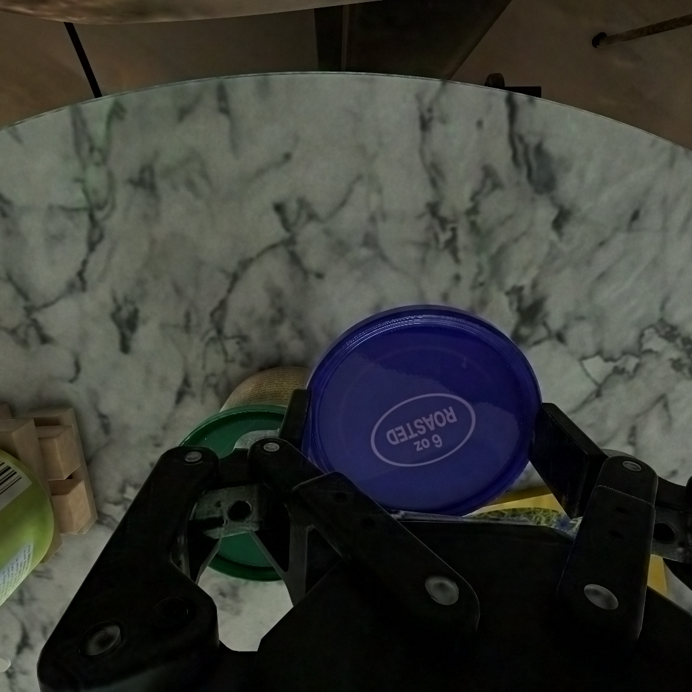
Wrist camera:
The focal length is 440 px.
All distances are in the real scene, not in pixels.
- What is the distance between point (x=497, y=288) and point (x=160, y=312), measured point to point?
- 7.3 inches
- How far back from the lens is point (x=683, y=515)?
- 4.3 inches
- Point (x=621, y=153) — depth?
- 8.9 inches
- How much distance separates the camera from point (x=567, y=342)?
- 9.9 inches
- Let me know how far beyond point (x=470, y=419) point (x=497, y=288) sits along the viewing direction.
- 3.3 inches
